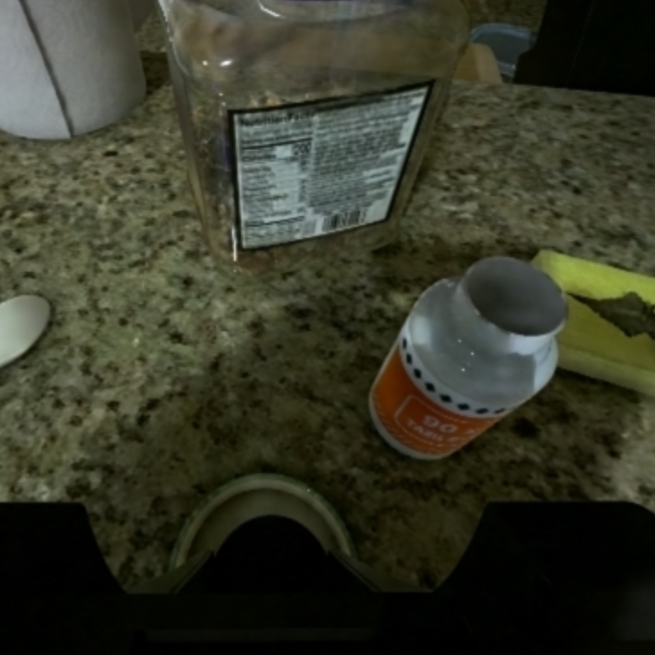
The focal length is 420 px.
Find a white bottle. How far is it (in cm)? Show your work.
Position in the image: (499, 346)
Edges: (423, 294), (507, 413)
Span in the image = √((507 - 423)² + (413 - 294)²) = 146 px
True span ≈ 4.9 cm
Depth = focal length · true span / span in the image = 420 · 4.9 / 146 = 14.1 cm
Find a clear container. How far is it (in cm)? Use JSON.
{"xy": [312, 114], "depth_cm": 17.4}
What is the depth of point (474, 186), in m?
0.315
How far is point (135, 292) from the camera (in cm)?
25.5
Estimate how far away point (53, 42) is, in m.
0.290
